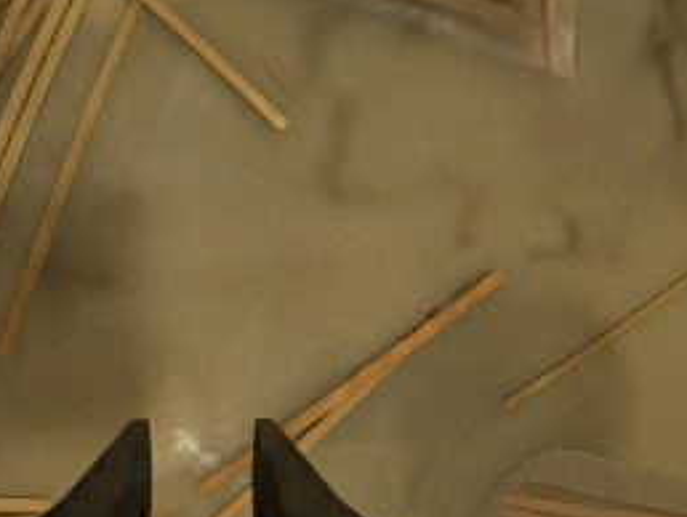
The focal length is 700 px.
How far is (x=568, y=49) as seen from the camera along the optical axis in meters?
0.275

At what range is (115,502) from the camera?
0.075 metres

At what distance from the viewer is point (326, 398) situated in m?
0.229

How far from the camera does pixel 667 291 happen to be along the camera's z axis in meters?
0.293

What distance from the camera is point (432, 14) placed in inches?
9.86
